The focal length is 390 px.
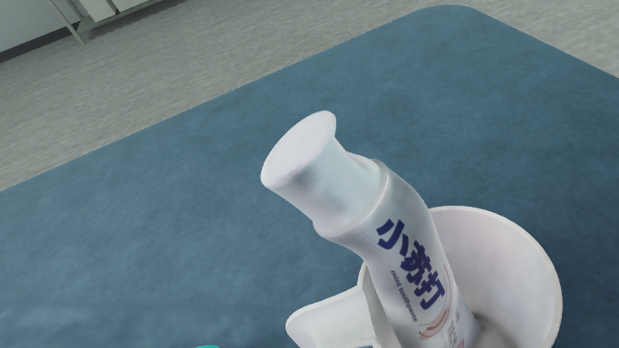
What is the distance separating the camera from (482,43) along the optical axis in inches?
17.18

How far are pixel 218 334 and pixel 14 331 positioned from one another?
195 millimetres

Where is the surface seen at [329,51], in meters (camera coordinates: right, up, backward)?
(0.030, 0.172, -0.539)

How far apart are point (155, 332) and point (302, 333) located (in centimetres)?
18.5

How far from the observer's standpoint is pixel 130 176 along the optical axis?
474 mm

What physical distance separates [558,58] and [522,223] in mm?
219

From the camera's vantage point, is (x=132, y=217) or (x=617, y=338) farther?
(x=132, y=217)

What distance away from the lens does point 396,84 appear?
17.06 inches

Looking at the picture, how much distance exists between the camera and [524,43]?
1.347 feet

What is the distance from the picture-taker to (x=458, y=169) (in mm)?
319

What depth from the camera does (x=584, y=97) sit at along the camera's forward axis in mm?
326

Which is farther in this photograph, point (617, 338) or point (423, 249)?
point (617, 338)

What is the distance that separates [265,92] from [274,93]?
15 mm

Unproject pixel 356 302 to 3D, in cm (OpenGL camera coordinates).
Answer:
(2.1, -5.4, -16.4)

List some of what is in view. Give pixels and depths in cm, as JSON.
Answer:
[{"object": "white toothpaste tube", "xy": [436, 347], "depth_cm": 17.3}]

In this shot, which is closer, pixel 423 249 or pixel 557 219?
pixel 423 249

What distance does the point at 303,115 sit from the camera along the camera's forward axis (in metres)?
0.450

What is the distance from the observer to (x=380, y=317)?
0.181 m
